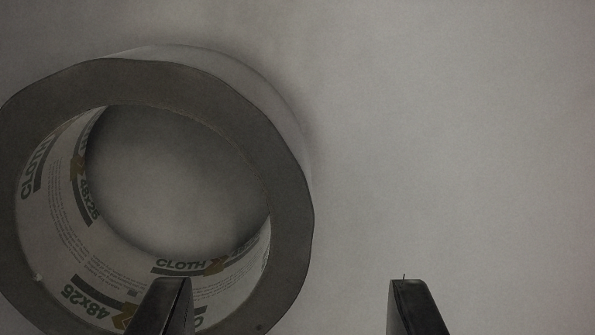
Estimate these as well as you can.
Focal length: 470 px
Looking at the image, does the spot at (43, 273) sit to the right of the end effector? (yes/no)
No
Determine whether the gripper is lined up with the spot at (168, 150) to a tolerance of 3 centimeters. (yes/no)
No
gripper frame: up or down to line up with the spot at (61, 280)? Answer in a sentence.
Move the gripper down.
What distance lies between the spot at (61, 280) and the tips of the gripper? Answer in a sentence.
It's 9.3 centimeters.
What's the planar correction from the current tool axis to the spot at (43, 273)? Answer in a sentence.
Move 7.7 centimeters to the left and 1.8 centimeters down.
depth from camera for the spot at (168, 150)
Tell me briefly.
Close to 18.4 centimeters.
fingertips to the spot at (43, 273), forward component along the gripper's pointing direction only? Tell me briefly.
About 4.6 centimeters.
